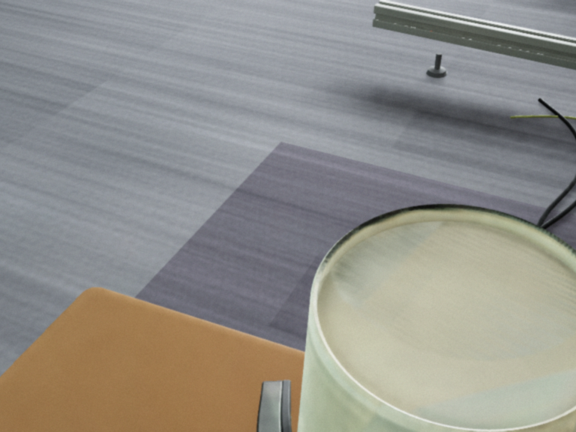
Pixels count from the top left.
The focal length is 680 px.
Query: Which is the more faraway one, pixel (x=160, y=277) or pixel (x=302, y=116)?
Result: I think pixel (x=302, y=116).
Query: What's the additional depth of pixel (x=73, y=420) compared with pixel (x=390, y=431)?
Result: By about 0.11m.
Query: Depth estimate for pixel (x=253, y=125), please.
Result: The camera is 2.04m from pixel (x=253, y=125).
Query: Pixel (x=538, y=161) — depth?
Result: Estimated at 1.86m.
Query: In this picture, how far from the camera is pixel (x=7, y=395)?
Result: Pixel (x=7, y=395) sits about 0.22m away.
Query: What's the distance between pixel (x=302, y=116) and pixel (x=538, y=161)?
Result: Around 0.70m.
